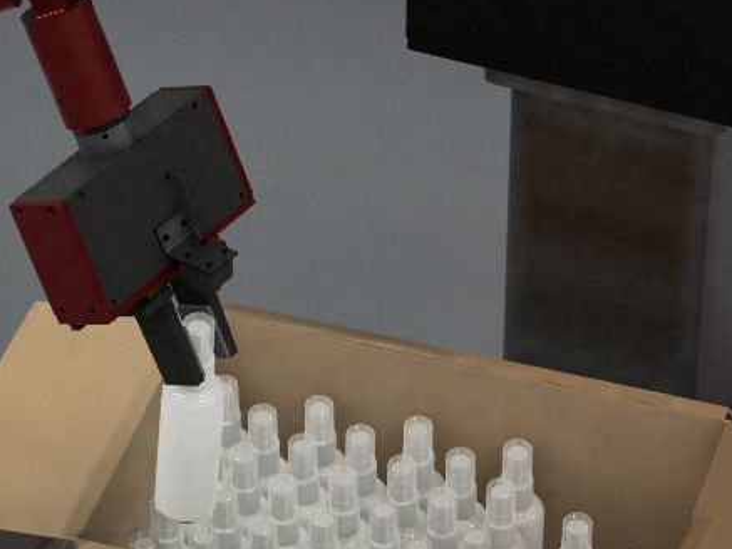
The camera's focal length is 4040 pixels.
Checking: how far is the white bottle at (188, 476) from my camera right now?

Approximately 2.54 m.

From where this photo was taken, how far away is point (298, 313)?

Approximately 4.35 m.

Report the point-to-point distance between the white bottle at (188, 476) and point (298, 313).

Approximately 1.82 m.

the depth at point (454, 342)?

Approximately 4.32 m.

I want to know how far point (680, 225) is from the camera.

Approximately 2.79 m.

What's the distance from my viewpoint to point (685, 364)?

Approximately 2.87 m.

